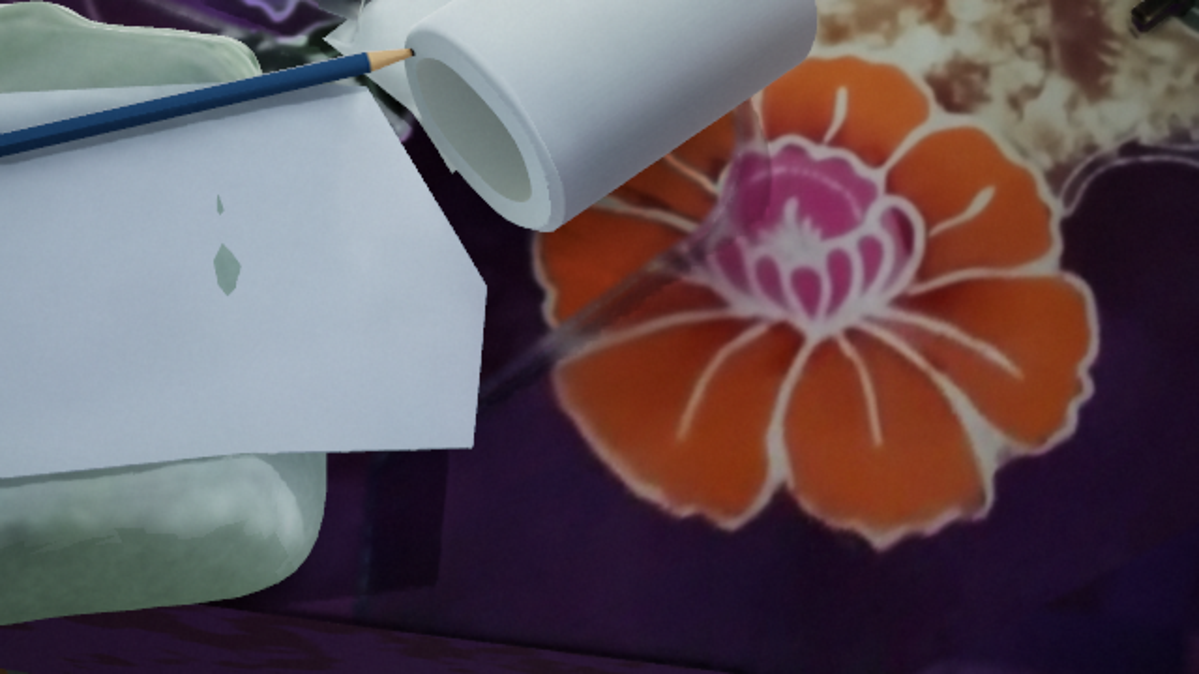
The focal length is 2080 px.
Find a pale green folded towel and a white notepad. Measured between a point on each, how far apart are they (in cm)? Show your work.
Pale green folded towel: pixel (270, 519), depth ≈ 59.7 cm
White notepad: pixel (102, 337), depth ≈ 59.6 cm
Gap across the image ≈ 7.1 cm
Depth gap = 59.7 − 59.6 = 0.1 cm
Straight-line distance = √(gap across the image² + depth gap²) = √(7.1² + 0.1²) = 7.1 cm
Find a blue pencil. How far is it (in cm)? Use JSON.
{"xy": [87, 126], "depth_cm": 61.0}
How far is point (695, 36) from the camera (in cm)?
62.9
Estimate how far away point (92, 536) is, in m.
0.584
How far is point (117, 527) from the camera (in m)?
0.585
